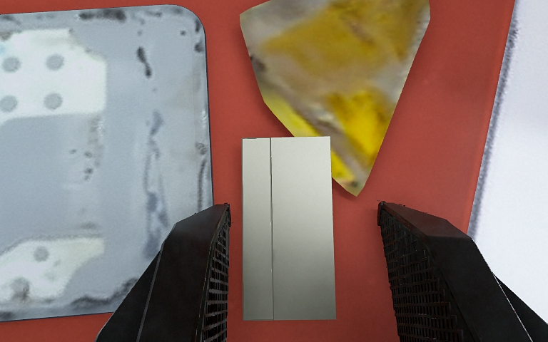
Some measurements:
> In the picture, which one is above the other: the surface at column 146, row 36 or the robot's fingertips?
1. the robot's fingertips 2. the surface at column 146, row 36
2
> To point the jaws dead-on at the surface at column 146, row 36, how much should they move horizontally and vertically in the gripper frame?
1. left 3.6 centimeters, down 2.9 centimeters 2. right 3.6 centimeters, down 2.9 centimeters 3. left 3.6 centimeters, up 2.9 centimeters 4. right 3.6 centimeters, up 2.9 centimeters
3
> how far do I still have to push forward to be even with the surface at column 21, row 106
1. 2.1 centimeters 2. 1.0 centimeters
1
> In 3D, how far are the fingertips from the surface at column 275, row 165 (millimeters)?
11 millimeters
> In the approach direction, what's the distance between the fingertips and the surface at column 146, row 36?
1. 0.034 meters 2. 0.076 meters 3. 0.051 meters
1
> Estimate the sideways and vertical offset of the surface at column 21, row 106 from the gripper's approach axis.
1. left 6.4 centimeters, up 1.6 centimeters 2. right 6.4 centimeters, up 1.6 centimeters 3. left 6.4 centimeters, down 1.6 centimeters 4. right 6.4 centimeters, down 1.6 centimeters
1
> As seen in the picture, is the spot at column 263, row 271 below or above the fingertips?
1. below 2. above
1
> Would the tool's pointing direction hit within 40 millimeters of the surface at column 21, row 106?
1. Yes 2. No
2
